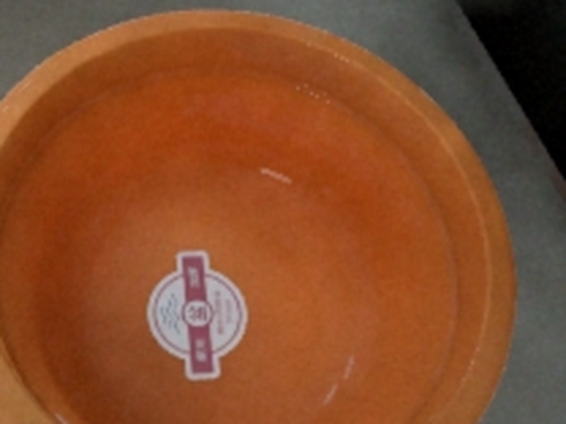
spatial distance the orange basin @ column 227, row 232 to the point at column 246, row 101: 9 cm
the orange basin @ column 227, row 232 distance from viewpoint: 56 cm
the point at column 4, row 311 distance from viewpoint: 43 cm
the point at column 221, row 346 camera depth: 52 cm
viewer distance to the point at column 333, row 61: 50 cm
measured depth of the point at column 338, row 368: 53 cm
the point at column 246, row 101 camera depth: 53 cm
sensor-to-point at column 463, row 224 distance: 48 cm
